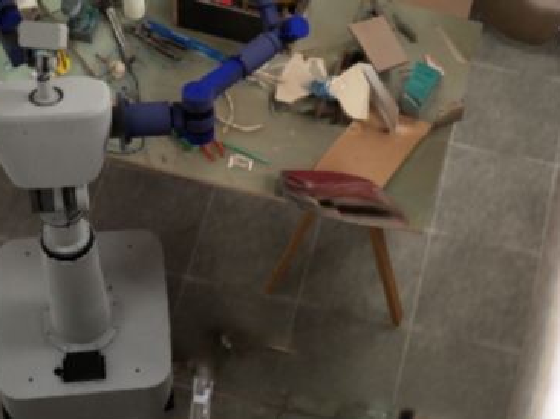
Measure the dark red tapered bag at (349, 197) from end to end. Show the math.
Actual size ≈ 36.2 cm
Opposite edges: (281, 181), (402, 211)
Size in the image = sqrt((402 - 281)^2 + (211 - 181)^2) = 125 px
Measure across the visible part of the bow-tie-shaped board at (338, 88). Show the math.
Actual size ≈ 25.7 cm
Opposite edges: (284, 81), (368, 93)
Size in the image = sqrt((368 - 284)^2 + (93 - 81)^2) = 85 px
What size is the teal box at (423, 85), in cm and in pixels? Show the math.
Actual size ≈ 16.7 cm
Opposite edges: (410, 117), (432, 67)
Size in the image = sqrt((432 - 410)^2 + (117 - 67)^2) = 55 px
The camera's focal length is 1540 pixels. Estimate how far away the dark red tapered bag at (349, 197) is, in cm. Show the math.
Distance = focal length * actual size / size in the image = 1540 * 36.2 / 125 = 446.0 cm
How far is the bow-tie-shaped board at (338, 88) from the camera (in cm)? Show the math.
Distance = focal length * actual size / size in the image = 1540 * 25.7 / 85 = 465.6 cm
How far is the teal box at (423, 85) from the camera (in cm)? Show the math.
Distance = focal length * actual size / size in the image = 1540 * 16.7 / 55 = 467.6 cm
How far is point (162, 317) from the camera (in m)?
4.957
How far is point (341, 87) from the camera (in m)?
4.661
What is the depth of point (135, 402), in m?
4.900
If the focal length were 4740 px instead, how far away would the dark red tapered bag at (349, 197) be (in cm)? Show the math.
Distance = focal length * actual size / size in the image = 4740 * 36.2 / 125 = 1372.7 cm
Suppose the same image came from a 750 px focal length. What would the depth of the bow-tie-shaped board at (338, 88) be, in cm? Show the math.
Distance = focal length * actual size / size in the image = 750 * 25.7 / 85 = 226.8 cm
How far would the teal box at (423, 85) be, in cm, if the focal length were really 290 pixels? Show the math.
Distance = focal length * actual size / size in the image = 290 * 16.7 / 55 = 88.1 cm
